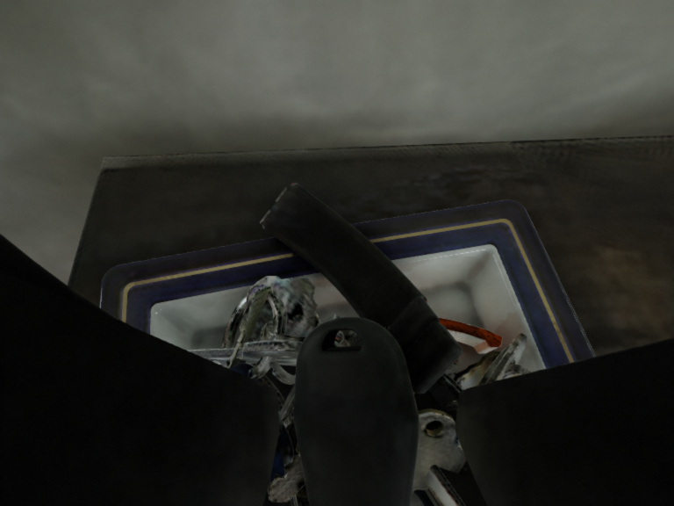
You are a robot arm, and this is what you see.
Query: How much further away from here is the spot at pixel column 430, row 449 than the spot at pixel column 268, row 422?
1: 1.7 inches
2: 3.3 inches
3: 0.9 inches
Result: 3
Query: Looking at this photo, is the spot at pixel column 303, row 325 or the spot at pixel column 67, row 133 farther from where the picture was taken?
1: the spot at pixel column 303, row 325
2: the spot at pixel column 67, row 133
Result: 2
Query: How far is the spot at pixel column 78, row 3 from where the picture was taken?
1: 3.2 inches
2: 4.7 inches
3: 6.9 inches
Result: 2
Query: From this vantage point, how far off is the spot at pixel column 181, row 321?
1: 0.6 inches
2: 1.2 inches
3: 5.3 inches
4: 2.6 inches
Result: 3
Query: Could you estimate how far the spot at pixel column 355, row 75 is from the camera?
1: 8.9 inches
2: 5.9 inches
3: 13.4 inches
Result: 2
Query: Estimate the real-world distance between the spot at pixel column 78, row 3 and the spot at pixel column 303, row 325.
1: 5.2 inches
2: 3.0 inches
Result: 1
